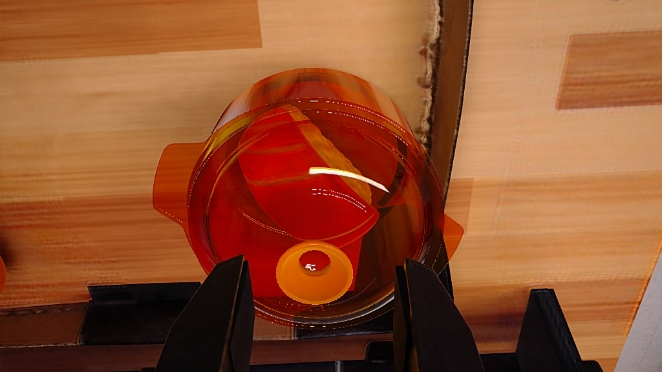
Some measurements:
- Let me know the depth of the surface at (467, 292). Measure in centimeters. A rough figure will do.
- That's 25 cm.
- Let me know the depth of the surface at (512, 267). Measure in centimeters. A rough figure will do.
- That's 24 cm.
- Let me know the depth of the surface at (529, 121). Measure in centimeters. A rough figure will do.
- That's 20 cm.
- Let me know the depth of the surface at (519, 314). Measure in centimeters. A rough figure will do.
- That's 26 cm.
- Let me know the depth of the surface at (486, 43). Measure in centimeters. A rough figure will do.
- That's 18 cm.
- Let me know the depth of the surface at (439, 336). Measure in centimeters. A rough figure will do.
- That's 12 cm.
